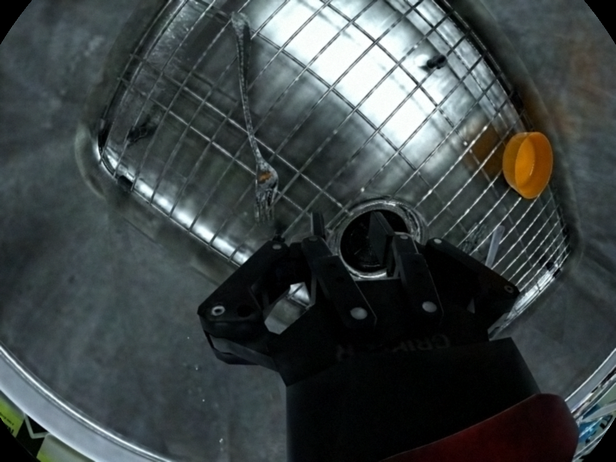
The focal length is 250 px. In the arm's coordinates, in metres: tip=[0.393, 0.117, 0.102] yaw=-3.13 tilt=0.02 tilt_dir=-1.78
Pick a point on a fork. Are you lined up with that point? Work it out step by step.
Fork: pixel (266, 171)
Where the gripper would land: (330, 189)
Offset right in the picture ~ -0.059 m
Offset up in the picture ~ 0.028 m
Picture right, in the arm's axes = (cos(yaw), sin(yaw)) = (cos(-3.13), sin(-3.13)) = (-1.000, -0.012)
Picture up, in the arm's axes = (-sin(yaw), cos(yaw)) = (0.012, -1.000)
Move = offset right * picture right + offset up * picture up = -0.059 * (-1.000, -0.012) + 0.028 * (0.012, -1.000) = (0.059, -0.027) m
Target = tip + move = (0.393, 0.117) + (0.059, -0.027) = (0.452, 0.090) m
Distance to move = sqrt(0.059**2 + (-0.027)**2) = 0.065 m
Lined up (within 0.02 m)? 0.065 >= 0.02, so no
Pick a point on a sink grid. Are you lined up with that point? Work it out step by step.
Sink grid: pixel (279, 234)
Where the gripper would land: (330, 189)
Offset right in the picture ~ -0.051 m
Offset up in the picture ~ -0.038 m
Picture right, in the arm's axes = (cos(yaw), sin(yaw)) = (cos(-3.13), sin(-3.13)) = (-1.000, -0.012)
Picture up, in the arm's axes = (-sin(yaw), cos(yaw)) = (0.012, -1.000)
Move = offset right * picture right + offset up * picture up = -0.051 * (-1.000, -0.012) + (-0.038) * (0.012, -1.000) = (0.051, 0.039) m
Target = tip + move = (0.393, 0.117) + (0.051, 0.039) = (0.444, 0.156) m
Distance to move = sqrt(0.051**2 + 0.039**2) = 0.064 m
Lined up (within 0.02 m)? 0.064 >= 0.02, so no
